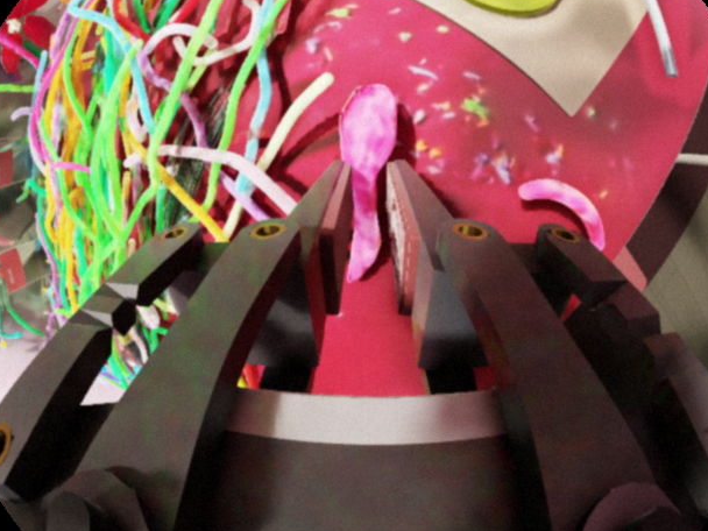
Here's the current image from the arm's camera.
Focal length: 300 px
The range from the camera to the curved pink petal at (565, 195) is 9 cm.
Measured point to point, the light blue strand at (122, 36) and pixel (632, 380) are 71 cm apart.
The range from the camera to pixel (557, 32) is 9 cm.
